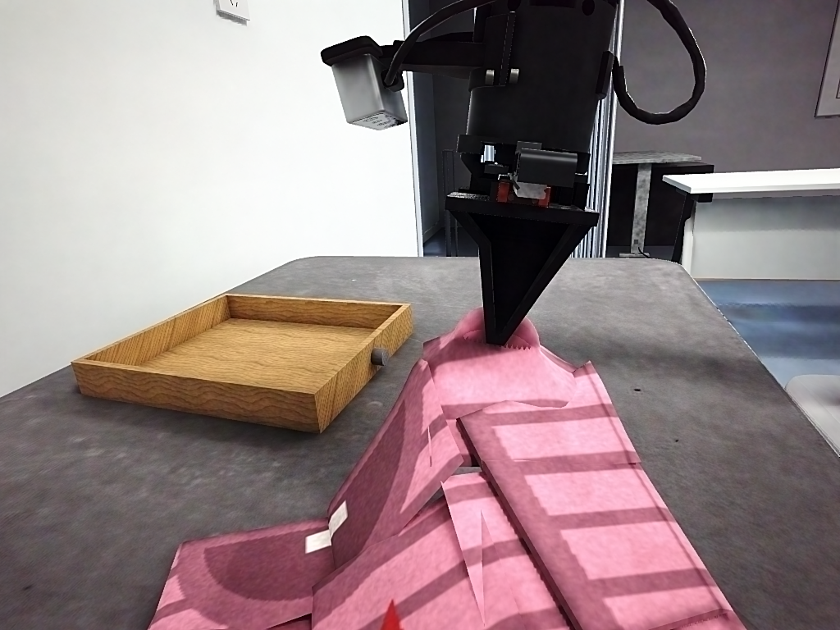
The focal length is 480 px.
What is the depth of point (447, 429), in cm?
22.3
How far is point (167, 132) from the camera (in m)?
0.715
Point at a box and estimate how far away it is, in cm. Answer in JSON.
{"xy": [213, 352], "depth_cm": 58.0}
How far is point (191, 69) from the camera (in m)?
0.755
